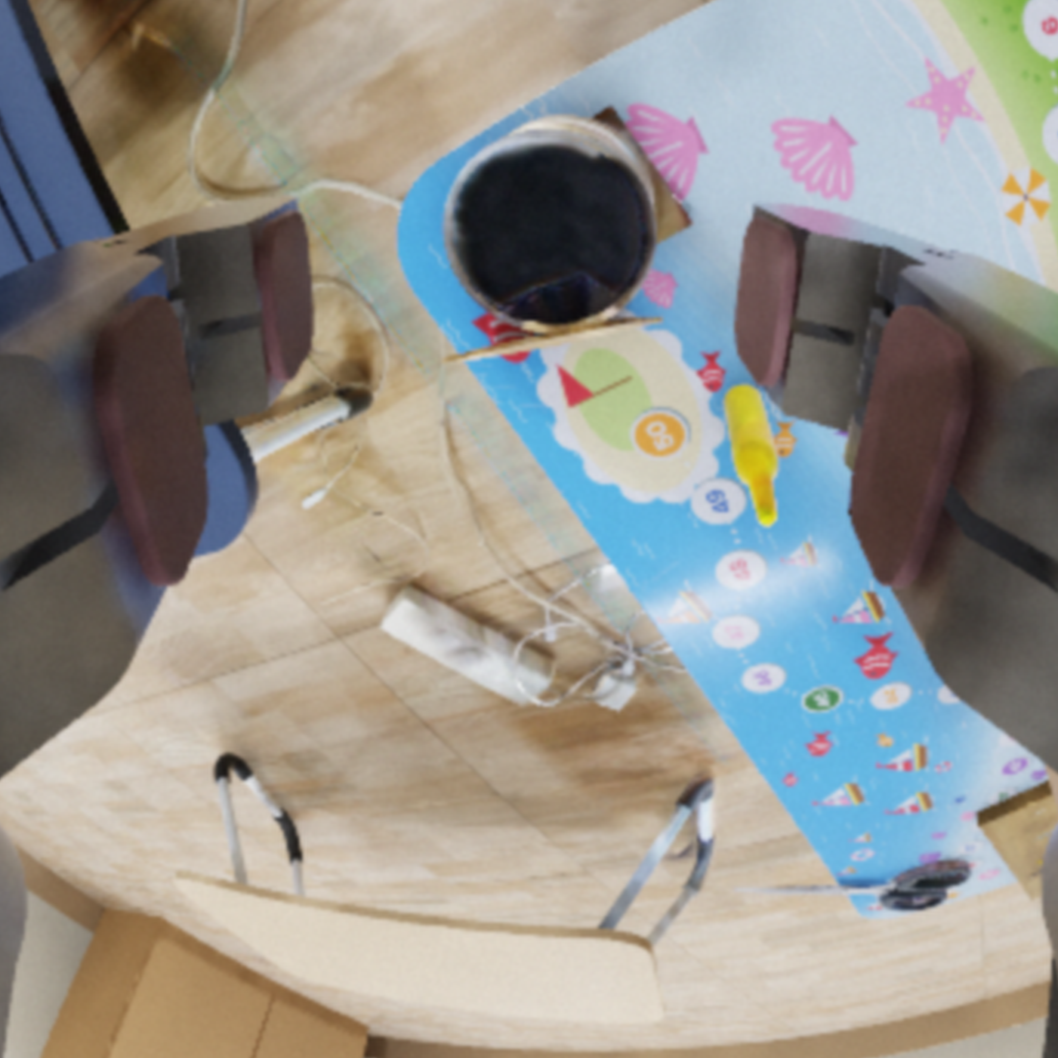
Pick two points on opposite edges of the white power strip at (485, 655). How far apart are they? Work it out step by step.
True span ≈ 18.8 cm
Endpoints: (391, 601), (545, 690)
Span in the image = √((545 − 391)² + (690 − 601)²) = 178 px
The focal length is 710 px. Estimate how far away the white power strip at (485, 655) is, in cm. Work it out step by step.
Distance = focal length × true span ÷ span in the image = 710 × 18.8 ÷ 178 = 75.0 cm
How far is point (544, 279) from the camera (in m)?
0.170
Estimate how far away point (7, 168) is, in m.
0.235
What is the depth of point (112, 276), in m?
0.064
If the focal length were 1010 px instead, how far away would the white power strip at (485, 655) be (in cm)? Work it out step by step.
Distance = focal length × true span ÷ span in the image = 1010 × 18.8 ÷ 178 = 106.7 cm
